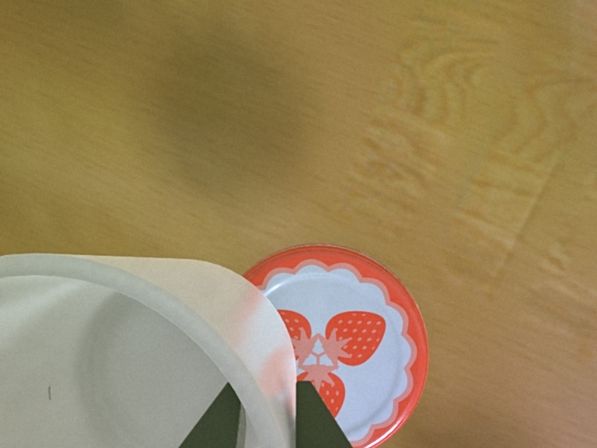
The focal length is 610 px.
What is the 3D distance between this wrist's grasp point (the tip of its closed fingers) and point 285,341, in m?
0.04

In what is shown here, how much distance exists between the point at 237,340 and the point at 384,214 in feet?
0.73

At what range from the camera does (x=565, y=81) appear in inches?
12.09

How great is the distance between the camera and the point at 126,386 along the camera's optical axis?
18.2 cm

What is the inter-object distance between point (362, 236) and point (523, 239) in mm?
82

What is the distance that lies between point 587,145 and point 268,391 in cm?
26.6

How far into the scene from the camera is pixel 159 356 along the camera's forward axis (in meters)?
0.18

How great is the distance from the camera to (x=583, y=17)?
0.31 m

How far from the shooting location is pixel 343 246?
23.1 centimetres

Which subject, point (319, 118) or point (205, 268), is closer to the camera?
point (205, 268)

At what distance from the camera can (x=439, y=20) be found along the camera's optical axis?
1.019 feet

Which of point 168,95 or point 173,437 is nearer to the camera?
point 173,437

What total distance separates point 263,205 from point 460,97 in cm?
11.6

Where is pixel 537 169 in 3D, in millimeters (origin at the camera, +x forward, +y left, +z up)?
(309, -121, 28)

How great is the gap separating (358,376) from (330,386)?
0.036 ft

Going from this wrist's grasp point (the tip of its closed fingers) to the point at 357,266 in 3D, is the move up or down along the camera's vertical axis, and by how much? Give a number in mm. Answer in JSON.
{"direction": "up", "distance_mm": 21}

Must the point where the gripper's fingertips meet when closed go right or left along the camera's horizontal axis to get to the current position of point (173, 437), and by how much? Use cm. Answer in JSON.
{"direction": "left", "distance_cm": 3.2}

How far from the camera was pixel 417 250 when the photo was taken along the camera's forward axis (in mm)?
314

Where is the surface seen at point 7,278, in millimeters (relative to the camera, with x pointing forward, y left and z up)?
(99, 48, -9)

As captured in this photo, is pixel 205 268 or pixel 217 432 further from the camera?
pixel 205 268

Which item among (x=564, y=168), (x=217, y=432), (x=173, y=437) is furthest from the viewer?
(x=564, y=168)

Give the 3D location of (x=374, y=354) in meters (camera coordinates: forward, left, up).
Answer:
(0.223, -0.028, -0.048)

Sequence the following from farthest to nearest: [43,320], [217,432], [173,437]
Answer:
[173,437] > [43,320] > [217,432]

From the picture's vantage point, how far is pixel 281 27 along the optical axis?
316 millimetres

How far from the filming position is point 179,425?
0.18 metres

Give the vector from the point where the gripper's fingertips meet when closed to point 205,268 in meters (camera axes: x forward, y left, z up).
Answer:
(0.031, 0.017, 0.026)

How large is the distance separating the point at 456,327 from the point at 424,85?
0.12m
